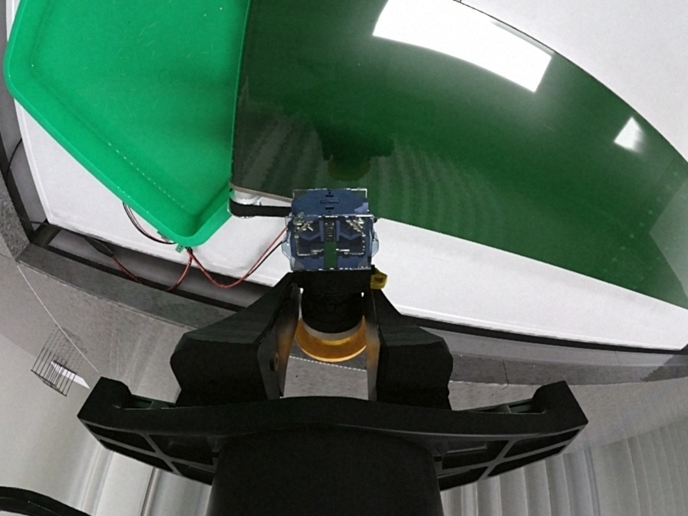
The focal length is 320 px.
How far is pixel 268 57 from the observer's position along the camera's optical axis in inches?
5.55

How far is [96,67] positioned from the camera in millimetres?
190

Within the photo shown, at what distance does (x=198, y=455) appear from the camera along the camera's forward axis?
2.80 inches

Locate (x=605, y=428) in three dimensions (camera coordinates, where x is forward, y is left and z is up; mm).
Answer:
(613, -767, -511)

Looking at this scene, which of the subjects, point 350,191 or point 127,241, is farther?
point 127,241

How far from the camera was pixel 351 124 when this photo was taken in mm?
167

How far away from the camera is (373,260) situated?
1.099ft

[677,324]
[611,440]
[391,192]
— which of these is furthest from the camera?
[611,440]

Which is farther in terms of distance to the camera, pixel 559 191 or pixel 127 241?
pixel 127 241

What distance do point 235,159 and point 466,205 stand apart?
0.154 meters

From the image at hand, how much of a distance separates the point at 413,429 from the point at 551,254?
228 millimetres

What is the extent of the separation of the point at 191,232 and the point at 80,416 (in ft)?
0.800

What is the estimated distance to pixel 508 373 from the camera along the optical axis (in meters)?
0.347

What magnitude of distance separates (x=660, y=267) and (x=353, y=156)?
0.347 metres

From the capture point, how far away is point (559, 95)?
0.452ft

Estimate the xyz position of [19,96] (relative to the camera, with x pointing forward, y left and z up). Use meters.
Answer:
(0.168, 0.330, 0.159)

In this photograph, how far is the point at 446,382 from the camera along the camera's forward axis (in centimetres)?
8.5
